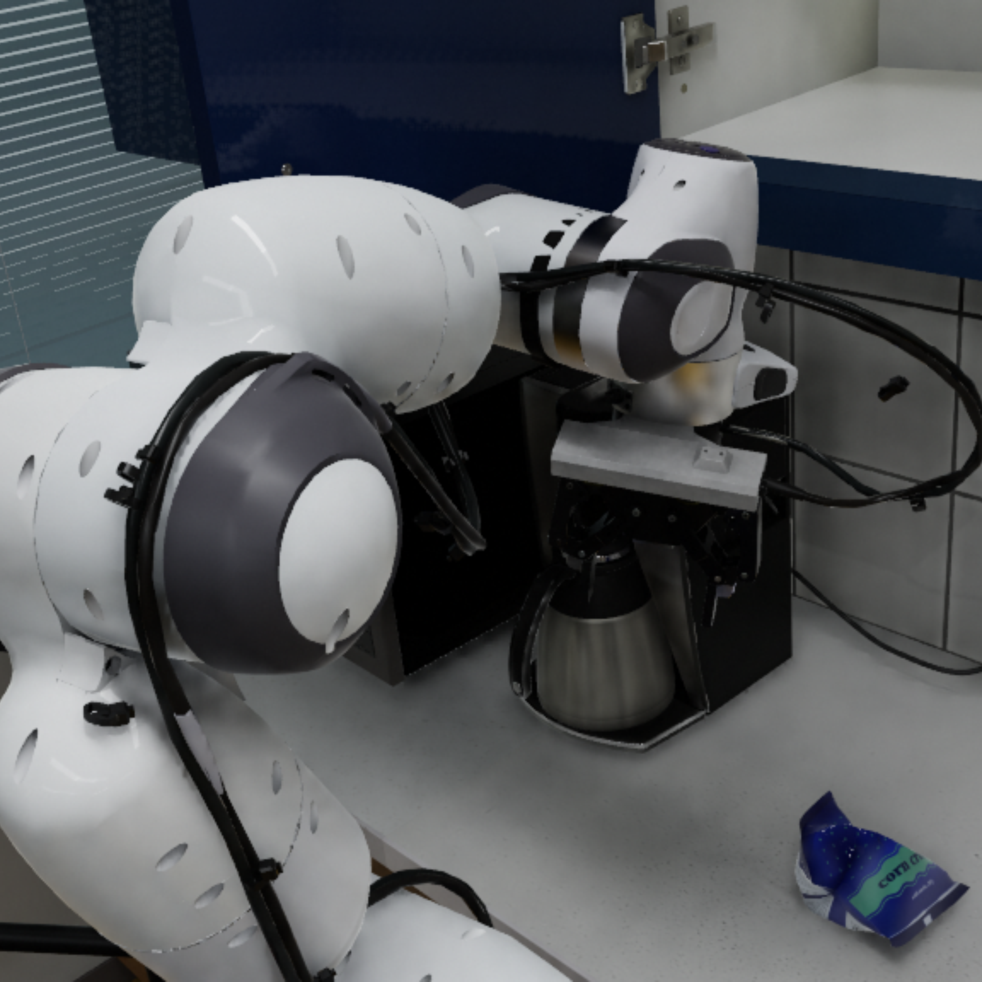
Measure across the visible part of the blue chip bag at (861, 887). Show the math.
Actual span ≈ 8.8 cm
Edges: (837, 923), (893, 840)
Span in pixels = √((893 − 837)² + (923 − 840)²) = 100 px
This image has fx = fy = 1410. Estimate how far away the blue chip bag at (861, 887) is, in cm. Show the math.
Distance = focal length × actual span ÷ span in pixels = 1410 × 8.8 ÷ 100 = 124.1 cm
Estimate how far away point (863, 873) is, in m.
1.22
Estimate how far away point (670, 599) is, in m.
1.46
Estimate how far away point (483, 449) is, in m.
1.59
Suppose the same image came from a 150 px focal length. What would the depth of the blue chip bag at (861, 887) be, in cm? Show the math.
Distance = focal length × actual span ÷ span in pixels = 150 × 8.8 ÷ 100 = 13.2 cm
